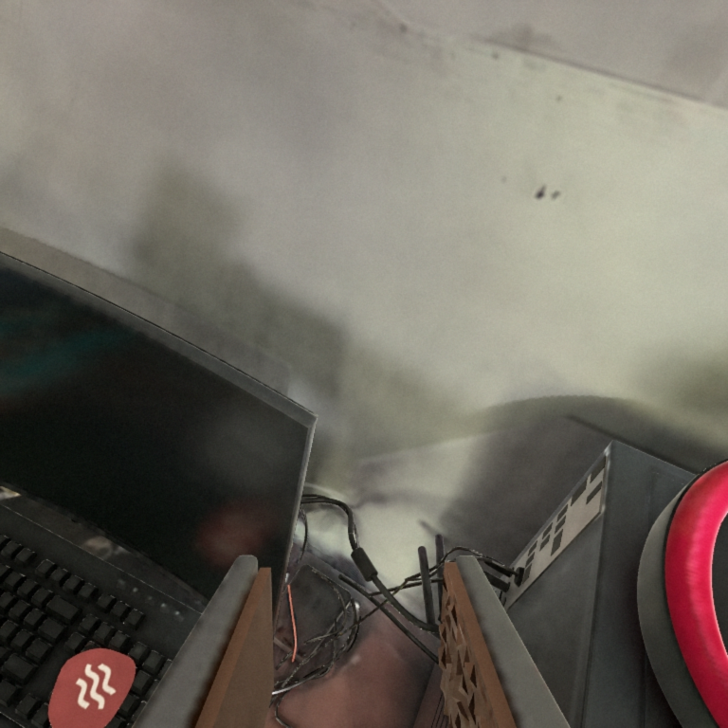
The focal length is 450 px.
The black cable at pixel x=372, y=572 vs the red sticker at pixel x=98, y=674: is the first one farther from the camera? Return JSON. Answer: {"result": false}
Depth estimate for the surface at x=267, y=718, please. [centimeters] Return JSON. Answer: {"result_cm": 48.3}
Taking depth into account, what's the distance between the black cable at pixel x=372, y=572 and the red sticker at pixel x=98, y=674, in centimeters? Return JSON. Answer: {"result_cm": 30.9}
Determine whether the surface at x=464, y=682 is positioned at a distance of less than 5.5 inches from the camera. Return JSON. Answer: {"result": true}
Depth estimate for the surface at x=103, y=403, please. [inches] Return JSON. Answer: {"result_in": 14.0}
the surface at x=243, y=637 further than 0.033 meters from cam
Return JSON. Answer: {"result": true}
